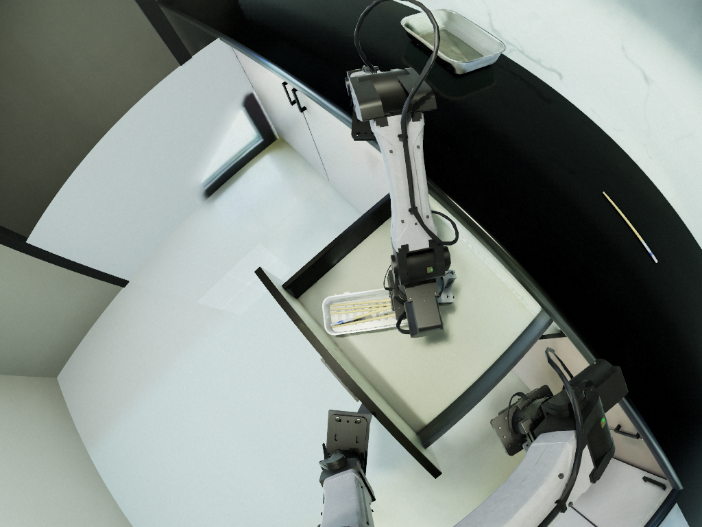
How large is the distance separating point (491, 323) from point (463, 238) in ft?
0.79

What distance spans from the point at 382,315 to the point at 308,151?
99.5 cm

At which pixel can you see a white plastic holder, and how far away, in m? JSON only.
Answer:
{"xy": [334, 300], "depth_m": 0.785}

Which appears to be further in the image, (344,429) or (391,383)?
(391,383)

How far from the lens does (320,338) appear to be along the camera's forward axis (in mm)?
673

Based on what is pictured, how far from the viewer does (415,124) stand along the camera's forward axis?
0.34 metres

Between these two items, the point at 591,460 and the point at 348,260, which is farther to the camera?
the point at 348,260

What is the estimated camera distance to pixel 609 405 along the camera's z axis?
0.24 m

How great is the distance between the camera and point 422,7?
9.88 inches

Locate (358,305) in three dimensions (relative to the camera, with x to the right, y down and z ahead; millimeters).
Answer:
(20, 107, 794)

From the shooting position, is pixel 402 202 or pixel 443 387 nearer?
pixel 402 202

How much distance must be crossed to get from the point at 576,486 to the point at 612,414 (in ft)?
2.54

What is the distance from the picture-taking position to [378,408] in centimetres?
59.3

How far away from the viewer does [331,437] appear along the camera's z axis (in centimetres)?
52.1

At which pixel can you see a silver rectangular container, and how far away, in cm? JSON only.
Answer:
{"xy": [463, 46], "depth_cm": 76.6}

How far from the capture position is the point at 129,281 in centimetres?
164.6

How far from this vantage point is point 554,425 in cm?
21.6

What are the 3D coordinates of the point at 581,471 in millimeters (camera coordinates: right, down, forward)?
(189, 171, 164)

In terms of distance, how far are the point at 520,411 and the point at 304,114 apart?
1129mm
